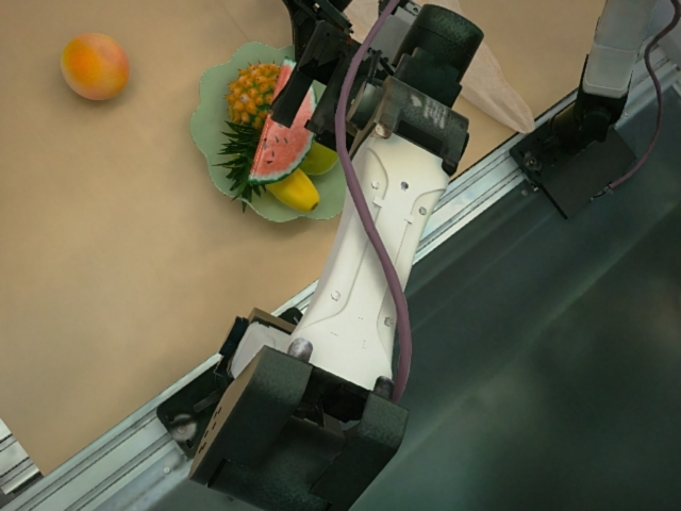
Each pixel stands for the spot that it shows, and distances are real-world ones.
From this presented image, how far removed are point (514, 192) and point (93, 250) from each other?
0.579 m

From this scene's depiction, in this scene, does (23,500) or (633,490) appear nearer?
(23,500)

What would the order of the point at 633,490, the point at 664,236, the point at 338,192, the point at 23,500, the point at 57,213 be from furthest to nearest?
the point at 664,236
the point at 633,490
the point at 338,192
the point at 57,213
the point at 23,500

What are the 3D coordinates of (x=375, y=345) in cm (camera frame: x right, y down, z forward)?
(2.0, 5.2, 39.0)

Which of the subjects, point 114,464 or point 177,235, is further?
point 177,235

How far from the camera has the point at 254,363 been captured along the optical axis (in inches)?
14.41

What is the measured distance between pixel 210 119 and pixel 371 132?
1.350 ft

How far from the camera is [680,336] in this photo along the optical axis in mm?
1008

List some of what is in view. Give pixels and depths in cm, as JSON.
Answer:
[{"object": "pineapple", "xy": [253, 85], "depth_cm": 79.8}, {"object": "peach", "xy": [88, 56], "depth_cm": 76.8}]

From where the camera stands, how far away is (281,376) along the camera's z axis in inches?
14.11

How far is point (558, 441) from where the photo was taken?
0.898 metres

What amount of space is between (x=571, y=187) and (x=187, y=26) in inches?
23.29

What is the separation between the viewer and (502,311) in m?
0.925

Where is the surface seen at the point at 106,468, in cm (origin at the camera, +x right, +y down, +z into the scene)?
(-24.9, 22.7, 72.5)

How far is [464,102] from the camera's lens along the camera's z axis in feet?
3.307

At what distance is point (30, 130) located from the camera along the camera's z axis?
79.9 cm

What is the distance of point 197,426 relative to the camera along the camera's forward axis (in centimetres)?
74.9

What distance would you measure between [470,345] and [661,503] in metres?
0.341
